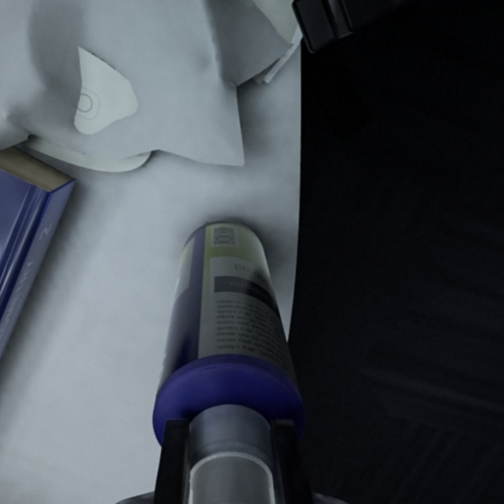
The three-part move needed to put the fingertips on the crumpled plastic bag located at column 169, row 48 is 26 mm to the left, 117 mm up and 134 mm forward.
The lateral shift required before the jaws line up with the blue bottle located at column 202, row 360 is 8 mm to the left.
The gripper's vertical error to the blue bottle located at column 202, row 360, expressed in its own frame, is 22 mm up.
